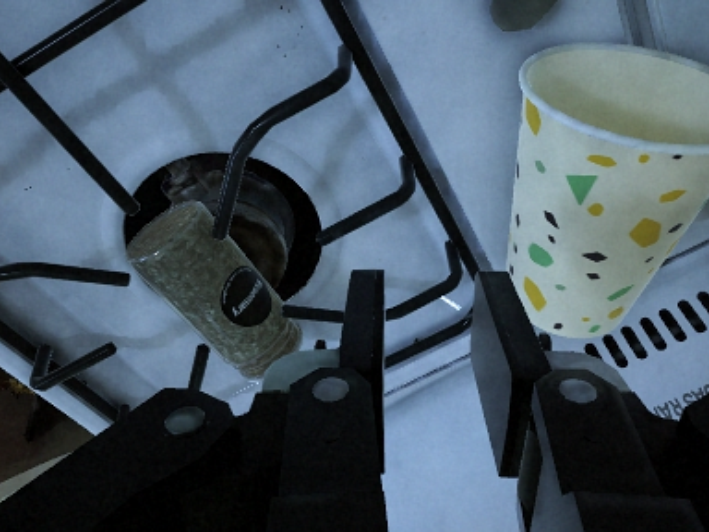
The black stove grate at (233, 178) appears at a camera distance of 23.7 centimeters.
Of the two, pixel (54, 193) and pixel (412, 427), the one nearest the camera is pixel (54, 193).
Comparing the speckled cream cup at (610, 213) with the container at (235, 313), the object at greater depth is the container.
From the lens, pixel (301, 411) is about 7.6 centimeters away.
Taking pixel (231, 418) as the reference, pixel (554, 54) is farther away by 16.6 centimeters.
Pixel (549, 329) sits 26.9 centimeters from the camera.
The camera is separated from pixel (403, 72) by 24.8 centimeters.
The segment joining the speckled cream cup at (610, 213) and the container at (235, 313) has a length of 16.6 centimeters.
